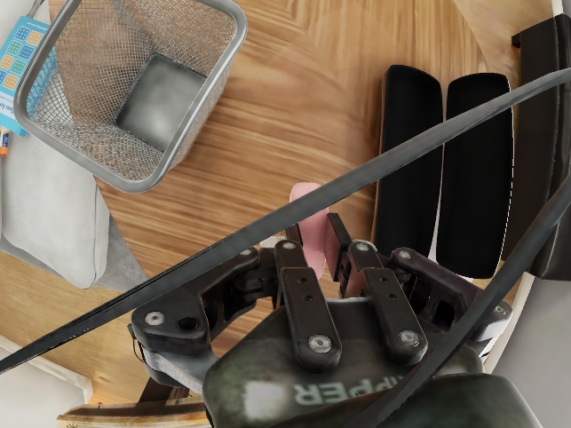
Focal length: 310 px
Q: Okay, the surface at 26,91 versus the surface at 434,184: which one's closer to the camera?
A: The surface at 26,91.
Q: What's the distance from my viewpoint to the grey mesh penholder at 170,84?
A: Around 21.2 centimetres.
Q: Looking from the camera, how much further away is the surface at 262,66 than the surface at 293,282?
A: Around 12.6 centimetres.
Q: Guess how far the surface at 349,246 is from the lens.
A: Around 13.1 centimetres.
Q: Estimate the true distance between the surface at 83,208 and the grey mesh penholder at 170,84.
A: Around 48.2 centimetres.
